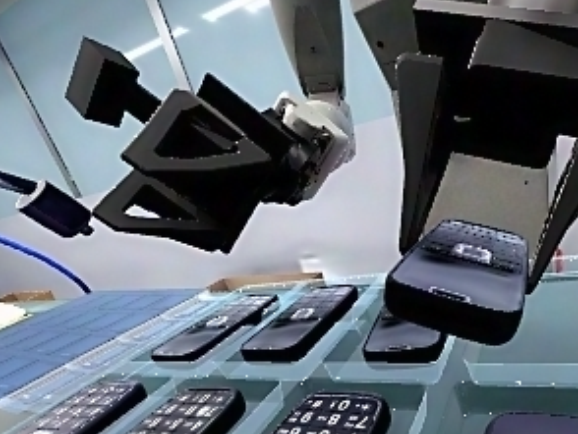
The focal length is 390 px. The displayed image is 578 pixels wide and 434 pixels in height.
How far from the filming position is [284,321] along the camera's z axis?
0.32m

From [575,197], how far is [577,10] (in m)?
0.08

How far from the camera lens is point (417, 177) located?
0.532ft

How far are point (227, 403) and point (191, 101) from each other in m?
0.18

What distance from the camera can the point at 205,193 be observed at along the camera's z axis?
0.32 m

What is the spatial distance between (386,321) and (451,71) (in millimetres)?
158

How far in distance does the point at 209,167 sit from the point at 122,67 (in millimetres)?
115

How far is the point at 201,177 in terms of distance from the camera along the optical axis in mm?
238

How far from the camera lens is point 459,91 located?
0.21 metres

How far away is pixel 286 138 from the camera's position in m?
0.29

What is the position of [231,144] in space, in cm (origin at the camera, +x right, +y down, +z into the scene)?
(-2.8, -3.8, 27.3)

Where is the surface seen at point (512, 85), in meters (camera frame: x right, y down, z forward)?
(0.092, -0.052, 0.156)

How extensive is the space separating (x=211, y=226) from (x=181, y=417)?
4.72 inches

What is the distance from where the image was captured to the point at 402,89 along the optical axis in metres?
0.17

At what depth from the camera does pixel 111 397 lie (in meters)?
0.28

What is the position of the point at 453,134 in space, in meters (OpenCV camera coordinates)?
(0.088, -0.041, 0.203)

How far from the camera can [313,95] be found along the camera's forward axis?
0.81 metres
